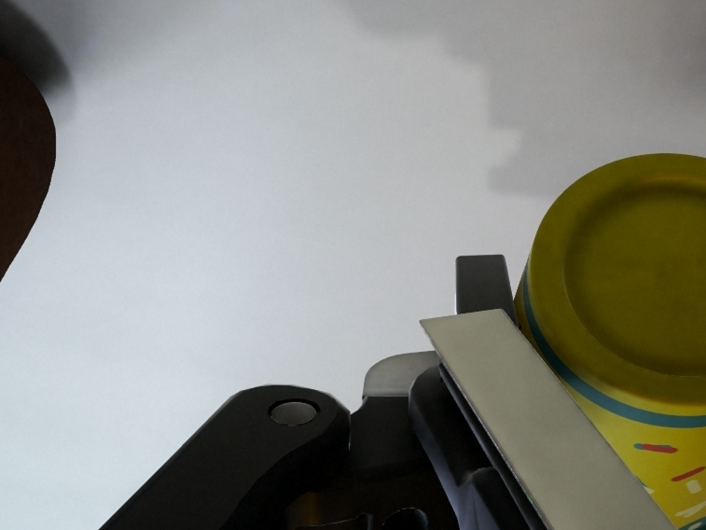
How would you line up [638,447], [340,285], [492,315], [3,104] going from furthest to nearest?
[340,285], [3,104], [638,447], [492,315]

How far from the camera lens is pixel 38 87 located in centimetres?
20.7

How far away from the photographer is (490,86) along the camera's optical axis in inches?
7.67

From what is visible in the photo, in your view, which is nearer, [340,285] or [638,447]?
[638,447]

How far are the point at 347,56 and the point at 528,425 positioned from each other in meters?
0.102

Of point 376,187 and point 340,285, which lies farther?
point 340,285

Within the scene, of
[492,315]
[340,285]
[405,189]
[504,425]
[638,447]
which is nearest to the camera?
[504,425]

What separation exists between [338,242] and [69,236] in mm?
57

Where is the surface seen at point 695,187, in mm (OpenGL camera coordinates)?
(45, 10, -152)

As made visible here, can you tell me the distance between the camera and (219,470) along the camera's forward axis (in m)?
0.112

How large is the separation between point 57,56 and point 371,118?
54 mm

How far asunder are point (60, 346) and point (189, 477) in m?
0.194

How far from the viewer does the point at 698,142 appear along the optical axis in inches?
7.95

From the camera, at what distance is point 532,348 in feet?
0.384

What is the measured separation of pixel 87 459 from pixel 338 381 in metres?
0.107

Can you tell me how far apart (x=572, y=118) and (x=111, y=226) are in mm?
100

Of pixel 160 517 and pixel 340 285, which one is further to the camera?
pixel 340 285

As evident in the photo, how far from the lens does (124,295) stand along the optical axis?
27.0cm

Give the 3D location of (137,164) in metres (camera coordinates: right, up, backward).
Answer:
(-0.041, 0.019, -0.224)

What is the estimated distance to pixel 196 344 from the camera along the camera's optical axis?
0.289 m

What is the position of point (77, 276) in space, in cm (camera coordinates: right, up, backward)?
(-6.1, -0.3, -26.4)

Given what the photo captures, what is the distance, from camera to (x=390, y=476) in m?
0.122

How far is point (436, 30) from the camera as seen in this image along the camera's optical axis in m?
0.184
